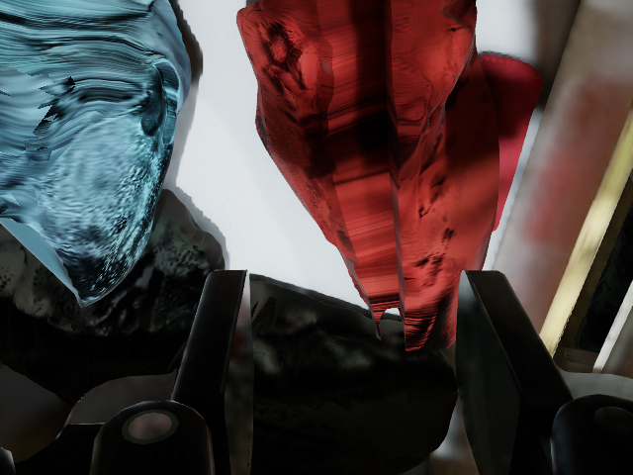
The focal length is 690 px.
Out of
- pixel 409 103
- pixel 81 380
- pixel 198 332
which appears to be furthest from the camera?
pixel 81 380

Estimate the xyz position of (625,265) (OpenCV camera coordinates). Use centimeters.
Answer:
(33.9, 3.1, 75.7)

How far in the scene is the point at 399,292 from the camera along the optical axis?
1.567 feet

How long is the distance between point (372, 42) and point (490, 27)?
10.2 centimetres

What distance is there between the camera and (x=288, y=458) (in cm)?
52.0

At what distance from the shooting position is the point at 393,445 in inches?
20.66

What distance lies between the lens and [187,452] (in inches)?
2.74

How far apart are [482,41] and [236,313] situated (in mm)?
399

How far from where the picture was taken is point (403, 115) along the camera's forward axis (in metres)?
0.37

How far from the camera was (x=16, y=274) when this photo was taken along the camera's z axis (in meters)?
0.50

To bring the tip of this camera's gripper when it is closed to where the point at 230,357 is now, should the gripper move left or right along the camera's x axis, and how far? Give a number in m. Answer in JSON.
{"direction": "left", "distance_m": 0.018}

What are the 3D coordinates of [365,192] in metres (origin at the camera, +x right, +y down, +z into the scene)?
(0.031, -0.028, 0.433)

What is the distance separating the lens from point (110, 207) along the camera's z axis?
0.41 m

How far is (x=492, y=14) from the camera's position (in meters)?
0.44

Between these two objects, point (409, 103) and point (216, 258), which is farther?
point (216, 258)

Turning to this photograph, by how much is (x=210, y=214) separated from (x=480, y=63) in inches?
9.31

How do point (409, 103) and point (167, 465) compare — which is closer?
point (167, 465)

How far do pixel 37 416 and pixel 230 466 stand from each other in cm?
59.6

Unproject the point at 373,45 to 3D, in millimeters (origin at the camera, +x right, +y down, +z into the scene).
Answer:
(32, -109, 393)

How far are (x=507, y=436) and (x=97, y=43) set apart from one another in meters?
0.40

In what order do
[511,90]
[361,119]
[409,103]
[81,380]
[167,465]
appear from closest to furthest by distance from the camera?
[167,465]
[409,103]
[361,119]
[511,90]
[81,380]

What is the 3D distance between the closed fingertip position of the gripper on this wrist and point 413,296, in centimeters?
33.2

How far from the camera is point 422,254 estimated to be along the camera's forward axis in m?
0.43

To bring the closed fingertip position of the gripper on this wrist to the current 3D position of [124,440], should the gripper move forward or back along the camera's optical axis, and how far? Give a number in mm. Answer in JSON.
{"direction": "back", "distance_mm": 49}

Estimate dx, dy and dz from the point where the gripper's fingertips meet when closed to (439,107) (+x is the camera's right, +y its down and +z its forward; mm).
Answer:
(62, -88, 268)

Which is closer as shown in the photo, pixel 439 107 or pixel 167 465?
pixel 167 465

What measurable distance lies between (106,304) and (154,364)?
0.199 feet
